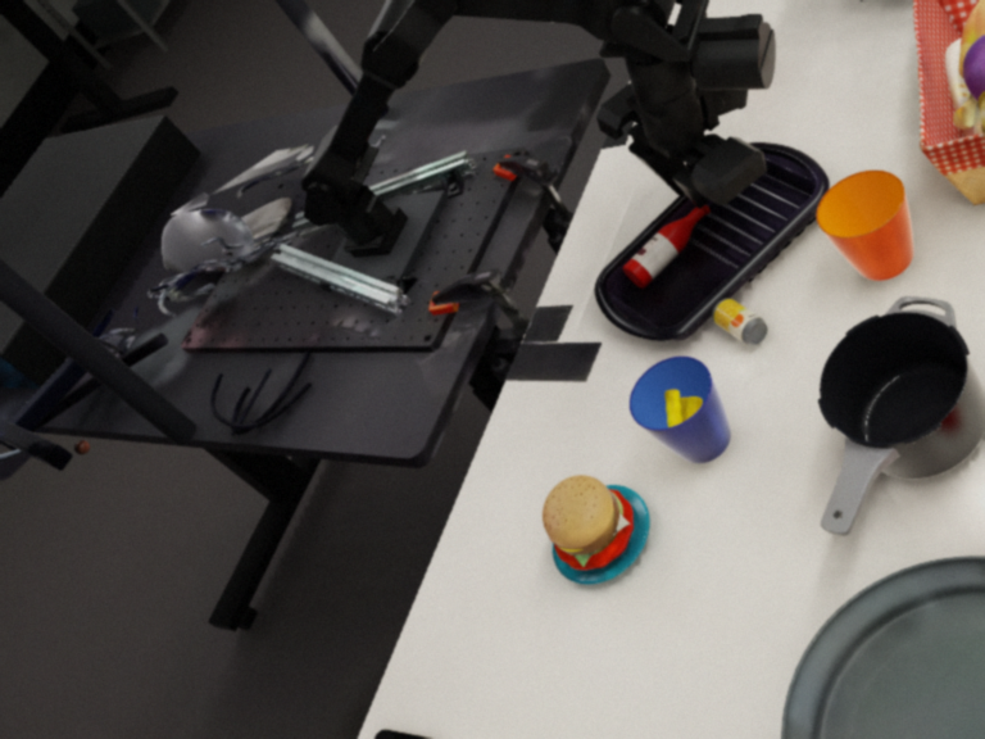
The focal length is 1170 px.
Comparing the red bottle located at (677, 231) with the toy hamburger located at (575, 521), the object at greater depth is the red bottle.
To fit around the orange cup located at (847, 216), the fingers should spread 73 mm.
A grasp on the toy hamburger located at (575, 521) requires a jaw opening of about 63 mm.
The orange cup located at (847, 216) has a depth from the camera of 1082 mm.
